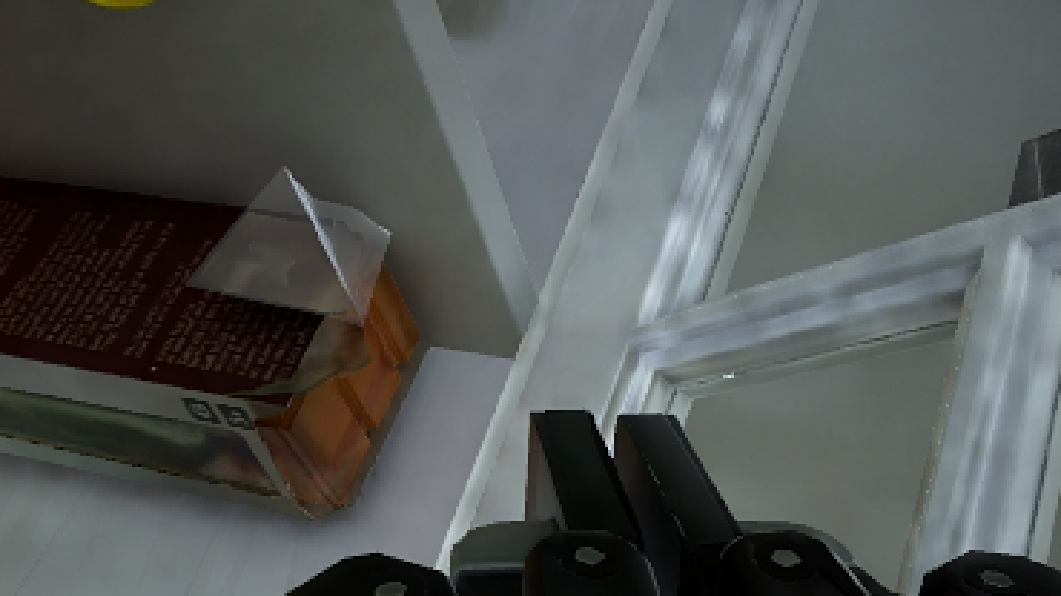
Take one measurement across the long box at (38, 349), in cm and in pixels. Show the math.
Real span: about 11.3 cm
Endpoints: (20, 455), (68, 183)
Apparent span = sqrt((68 - 20)^2 + (455 - 183)^2) = 276 px
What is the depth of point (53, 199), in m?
0.53
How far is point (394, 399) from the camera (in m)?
0.52
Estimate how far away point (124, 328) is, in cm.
47.6
